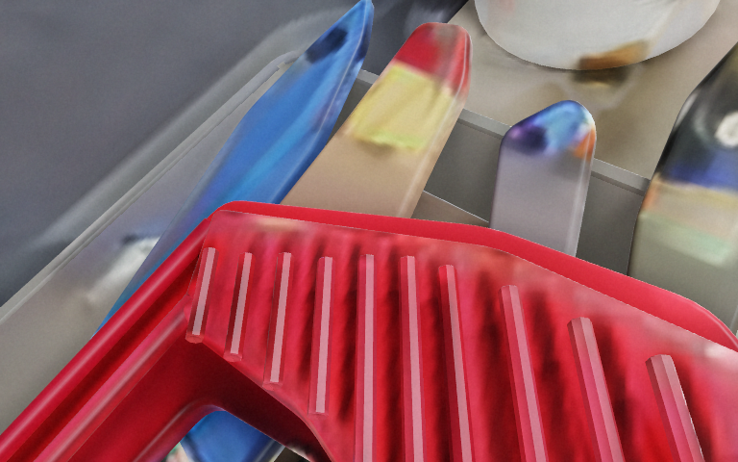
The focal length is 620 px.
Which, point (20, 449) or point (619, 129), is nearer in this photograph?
point (20, 449)

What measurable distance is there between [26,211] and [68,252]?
0.016 m

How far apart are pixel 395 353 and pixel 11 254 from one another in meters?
0.120

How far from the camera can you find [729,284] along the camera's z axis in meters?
0.112

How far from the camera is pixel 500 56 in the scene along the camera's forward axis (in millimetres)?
257

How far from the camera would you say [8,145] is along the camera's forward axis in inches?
6.06

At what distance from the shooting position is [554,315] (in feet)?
0.315

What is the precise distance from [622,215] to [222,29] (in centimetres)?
12.7

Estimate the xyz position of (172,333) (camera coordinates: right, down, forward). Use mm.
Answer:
(-40, 21, 125)

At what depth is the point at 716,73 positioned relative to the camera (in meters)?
0.140

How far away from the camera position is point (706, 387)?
81 millimetres

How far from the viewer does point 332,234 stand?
126mm

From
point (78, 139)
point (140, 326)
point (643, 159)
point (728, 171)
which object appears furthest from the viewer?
point (643, 159)

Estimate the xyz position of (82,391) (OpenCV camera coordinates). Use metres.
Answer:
(-0.066, 0.037, 0.143)

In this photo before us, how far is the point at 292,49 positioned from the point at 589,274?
14.2 cm

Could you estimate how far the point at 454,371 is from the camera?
90mm

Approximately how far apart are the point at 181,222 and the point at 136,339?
0.035m

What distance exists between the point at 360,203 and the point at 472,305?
0.179ft

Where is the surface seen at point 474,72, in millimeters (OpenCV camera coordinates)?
(43, -65, 255)

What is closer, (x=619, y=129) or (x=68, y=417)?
(x=68, y=417)

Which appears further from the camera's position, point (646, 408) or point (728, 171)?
point (728, 171)

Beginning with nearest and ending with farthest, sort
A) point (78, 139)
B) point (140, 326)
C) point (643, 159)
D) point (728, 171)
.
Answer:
point (728, 171)
point (140, 326)
point (78, 139)
point (643, 159)

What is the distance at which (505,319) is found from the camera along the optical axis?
0.298 ft
